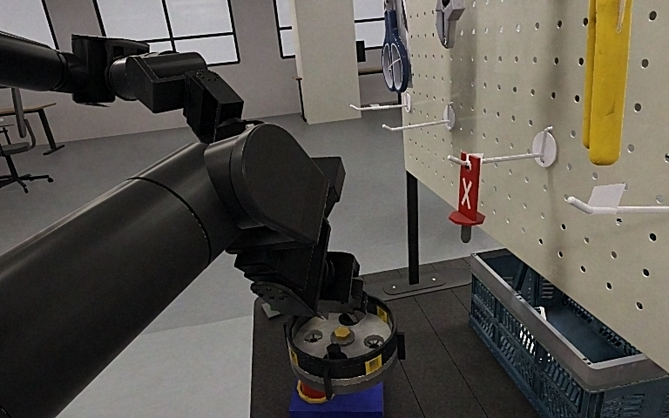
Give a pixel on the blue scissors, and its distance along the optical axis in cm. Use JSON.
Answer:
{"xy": [403, 76], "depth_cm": 49.3}

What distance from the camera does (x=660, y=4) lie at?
0.260 metres

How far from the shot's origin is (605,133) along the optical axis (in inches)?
7.75

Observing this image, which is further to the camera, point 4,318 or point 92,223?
point 92,223

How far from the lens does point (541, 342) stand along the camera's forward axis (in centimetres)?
55.1

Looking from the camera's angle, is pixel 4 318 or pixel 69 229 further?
pixel 69 229

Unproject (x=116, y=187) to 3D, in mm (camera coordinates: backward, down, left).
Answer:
(-243, -12, 127)

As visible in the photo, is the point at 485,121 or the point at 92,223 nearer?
the point at 92,223

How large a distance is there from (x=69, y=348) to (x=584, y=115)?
0.928 feet

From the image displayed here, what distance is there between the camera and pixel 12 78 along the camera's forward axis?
66.5cm

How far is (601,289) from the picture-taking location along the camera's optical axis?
35.1cm

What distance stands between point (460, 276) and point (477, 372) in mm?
288

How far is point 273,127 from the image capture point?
0.274 m

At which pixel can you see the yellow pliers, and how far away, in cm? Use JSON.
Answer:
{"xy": [610, 77], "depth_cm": 18.7}

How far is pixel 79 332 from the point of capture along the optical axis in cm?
18.4

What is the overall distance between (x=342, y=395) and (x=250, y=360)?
1.257 metres

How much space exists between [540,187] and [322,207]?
0.233 meters

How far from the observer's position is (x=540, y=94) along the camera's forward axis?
0.384 m

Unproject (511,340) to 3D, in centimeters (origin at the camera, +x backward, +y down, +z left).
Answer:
(-63.3, 20.0, -26.9)
